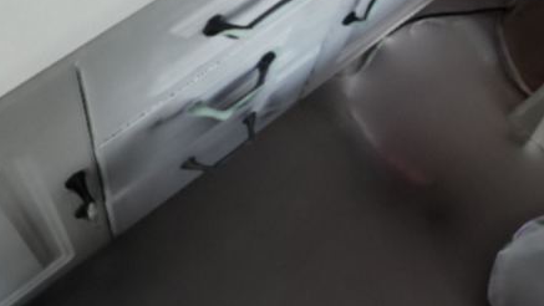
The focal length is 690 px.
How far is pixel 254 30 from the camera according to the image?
0.65 meters

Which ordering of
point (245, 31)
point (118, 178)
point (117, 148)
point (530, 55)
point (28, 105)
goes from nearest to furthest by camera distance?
1. point (28, 105)
2. point (245, 31)
3. point (117, 148)
4. point (118, 178)
5. point (530, 55)

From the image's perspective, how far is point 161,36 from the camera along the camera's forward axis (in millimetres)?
610

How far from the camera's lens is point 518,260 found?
1.13 m

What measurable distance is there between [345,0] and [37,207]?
47.9 centimetres

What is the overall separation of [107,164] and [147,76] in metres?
0.17

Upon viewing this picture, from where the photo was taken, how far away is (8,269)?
821 millimetres

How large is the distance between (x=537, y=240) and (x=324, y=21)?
522 millimetres

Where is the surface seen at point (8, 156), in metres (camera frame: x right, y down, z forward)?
(-0.231, 0.003, 0.593)

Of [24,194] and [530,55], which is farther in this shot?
[530,55]

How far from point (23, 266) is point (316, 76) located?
22.36 inches

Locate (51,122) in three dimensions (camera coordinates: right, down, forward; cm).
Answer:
(-19.3, -2.7, 59.4)

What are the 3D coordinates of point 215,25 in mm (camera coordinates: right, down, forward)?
(-53, -121, 647)

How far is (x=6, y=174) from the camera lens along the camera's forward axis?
61.7 cm

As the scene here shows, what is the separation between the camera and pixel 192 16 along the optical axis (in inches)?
24.31

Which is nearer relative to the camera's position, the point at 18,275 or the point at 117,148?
the point at 117,148

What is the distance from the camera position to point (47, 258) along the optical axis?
905 millimetres

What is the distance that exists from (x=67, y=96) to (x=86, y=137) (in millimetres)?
106

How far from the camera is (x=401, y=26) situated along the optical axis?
1382 mm

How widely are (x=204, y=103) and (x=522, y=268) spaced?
0.60 metres

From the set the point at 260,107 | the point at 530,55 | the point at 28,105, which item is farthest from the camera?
the point at 530,55

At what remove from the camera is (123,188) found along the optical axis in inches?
35.50

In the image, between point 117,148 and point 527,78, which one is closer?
point 117,148
